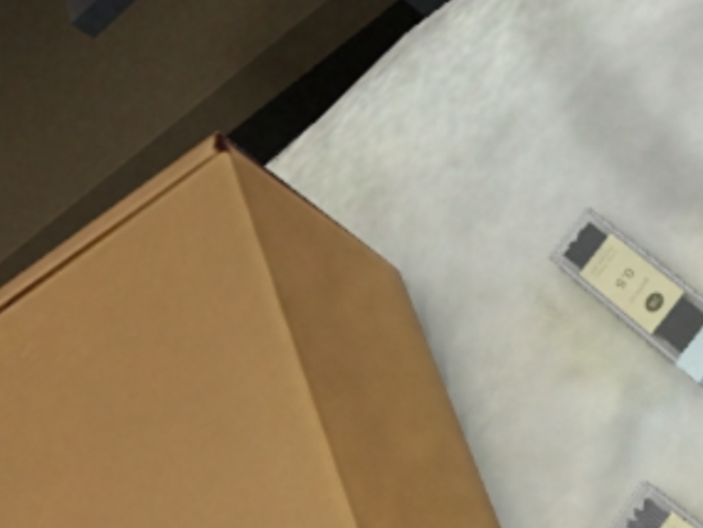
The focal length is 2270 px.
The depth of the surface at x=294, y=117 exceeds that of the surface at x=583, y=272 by 148 centimetres.
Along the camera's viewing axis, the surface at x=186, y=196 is 60 centimetres out.
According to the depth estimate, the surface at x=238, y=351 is 56 centimetres from the camera.
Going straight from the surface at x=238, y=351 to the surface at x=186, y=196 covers 6 centimetres.
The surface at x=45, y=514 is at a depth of 58 centimetres.
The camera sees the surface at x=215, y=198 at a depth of 59 centimetres.
